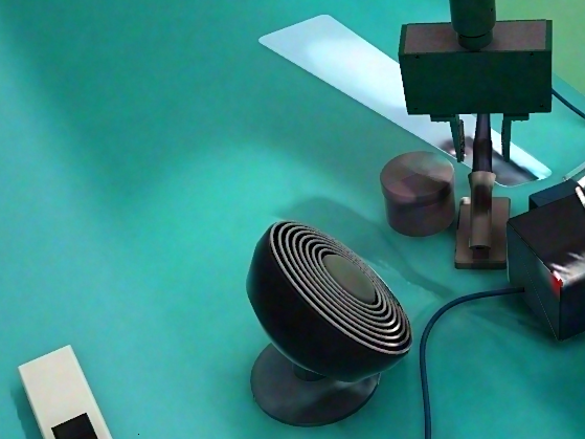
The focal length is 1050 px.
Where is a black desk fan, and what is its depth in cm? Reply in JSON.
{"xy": [315, 364], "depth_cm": 99.0}
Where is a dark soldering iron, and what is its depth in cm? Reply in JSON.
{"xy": [479, 162], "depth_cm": 117.6}
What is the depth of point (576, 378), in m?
1.05
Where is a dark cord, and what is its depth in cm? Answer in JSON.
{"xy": [574, 109], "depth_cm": 134.4}
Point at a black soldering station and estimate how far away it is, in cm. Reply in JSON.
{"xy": [563, 265], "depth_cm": 103.5}
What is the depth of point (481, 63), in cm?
103.6
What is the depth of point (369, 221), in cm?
126.0
